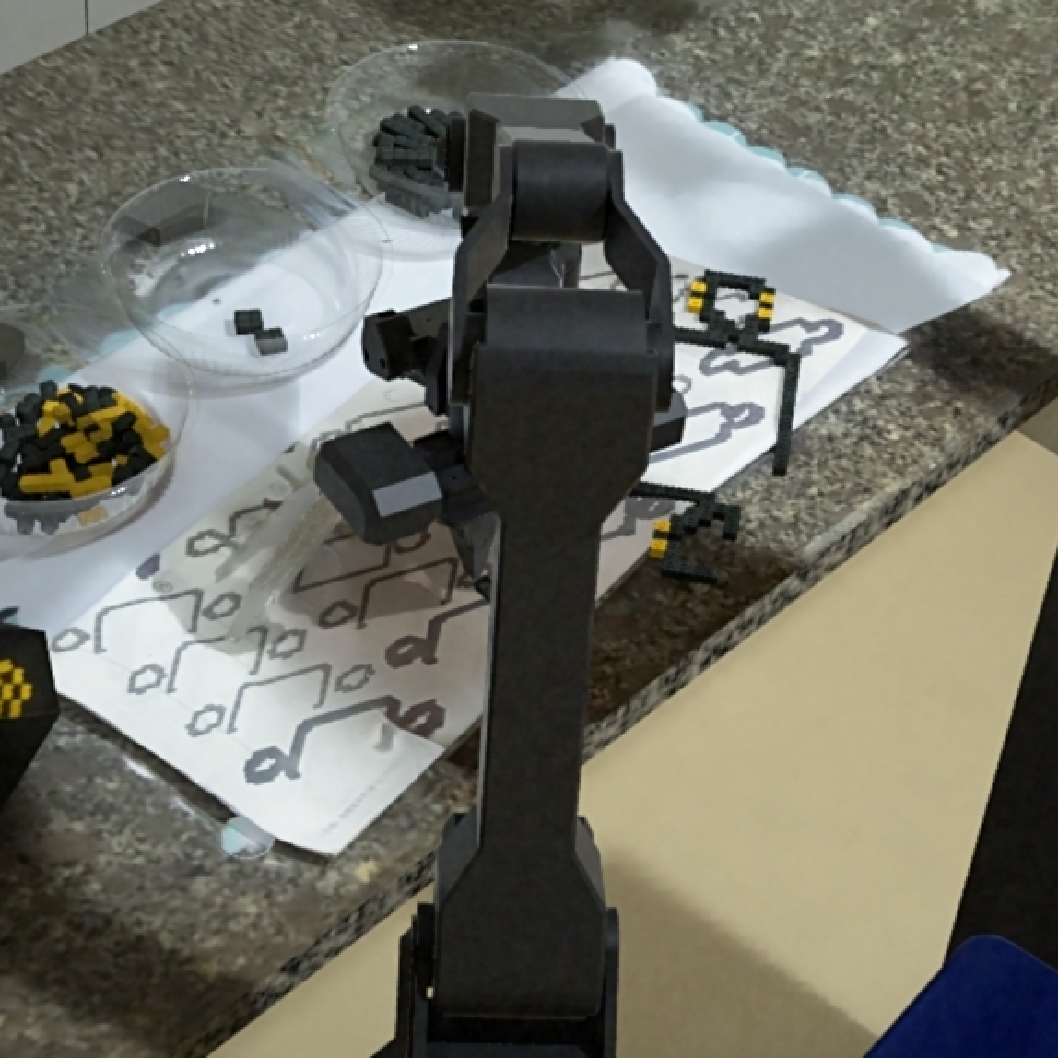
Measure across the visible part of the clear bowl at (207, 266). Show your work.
Actual span ≈ 16.4 cm
Opposite edges: (99, 271), (392, 271)
Span in the image = 392 - 99 = 293 px
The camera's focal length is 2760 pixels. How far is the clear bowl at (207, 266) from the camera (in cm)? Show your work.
Depth = focal length · actual span / span in the image = 2760 · 16.4 / 293 = 154.5 cm
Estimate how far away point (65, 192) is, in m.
1.680
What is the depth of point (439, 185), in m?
1.689
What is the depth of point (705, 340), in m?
1.614
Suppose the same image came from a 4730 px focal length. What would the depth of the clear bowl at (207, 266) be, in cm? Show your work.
Depth = focal length · actual span / span in the image = 4730 · 16.4 / 293 = 264.8 cm
